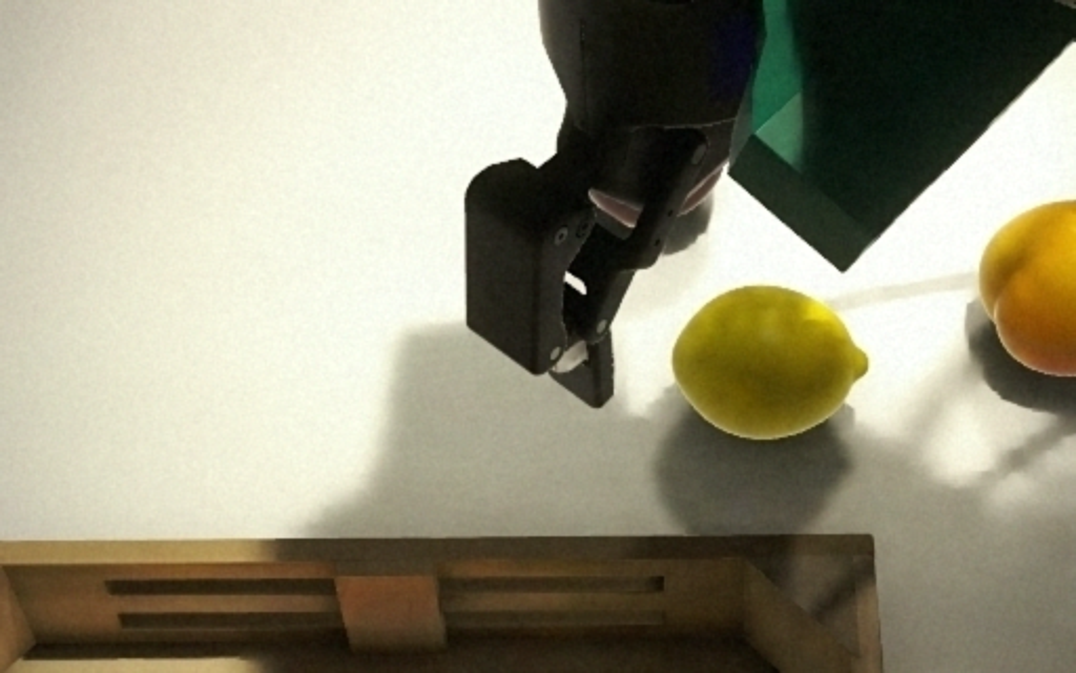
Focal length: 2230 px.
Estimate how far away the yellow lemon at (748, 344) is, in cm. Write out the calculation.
Actual span ≈ 5.5 cm
Edge pixels: (707, 303), (824, 420)
Span in the image = √((824 - 707)² + (420 - 303)²) = 165 px
Depth = focal length · actual span / span in the image = 2230 · 5.5 / 165 = 74.3 cm
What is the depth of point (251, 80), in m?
0.878
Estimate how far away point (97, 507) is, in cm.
75.9
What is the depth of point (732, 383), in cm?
72.7
